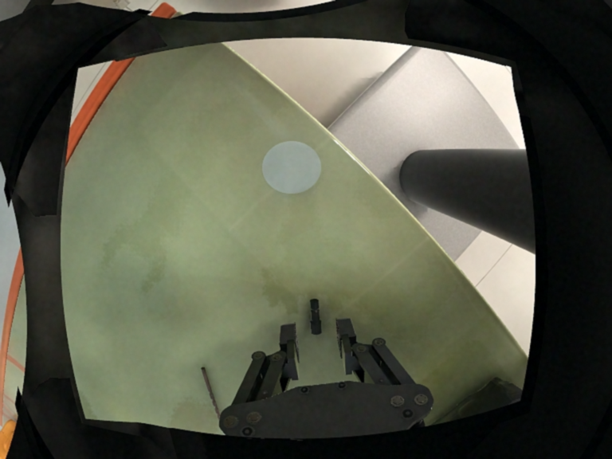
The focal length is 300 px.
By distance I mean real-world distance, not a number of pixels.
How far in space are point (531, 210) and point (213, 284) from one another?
302 mm

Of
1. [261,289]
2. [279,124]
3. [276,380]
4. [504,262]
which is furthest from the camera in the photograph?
[504,262]

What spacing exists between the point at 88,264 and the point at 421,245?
9.20 inches

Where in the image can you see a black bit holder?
(315, 326)

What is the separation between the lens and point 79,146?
0.513ft

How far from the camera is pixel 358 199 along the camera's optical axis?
0.567 feet

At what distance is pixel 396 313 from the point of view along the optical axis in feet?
0.631

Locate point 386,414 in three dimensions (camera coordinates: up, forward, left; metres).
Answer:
(-0.074, 0.099, -0.032)

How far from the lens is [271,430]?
0.322ft

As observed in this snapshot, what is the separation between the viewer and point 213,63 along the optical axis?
15.0cm

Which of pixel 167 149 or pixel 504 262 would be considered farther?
pixel 504 262

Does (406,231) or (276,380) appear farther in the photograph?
(406,231)

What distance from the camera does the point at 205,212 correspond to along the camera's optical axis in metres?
0.171

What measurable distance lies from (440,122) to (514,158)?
1.262 ft

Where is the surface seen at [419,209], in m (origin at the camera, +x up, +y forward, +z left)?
(0.049, 0.678, -0.273)

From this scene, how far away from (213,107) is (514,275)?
130.2 centimetres

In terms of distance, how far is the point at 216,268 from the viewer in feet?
0.590

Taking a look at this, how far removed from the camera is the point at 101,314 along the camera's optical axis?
18.6cm
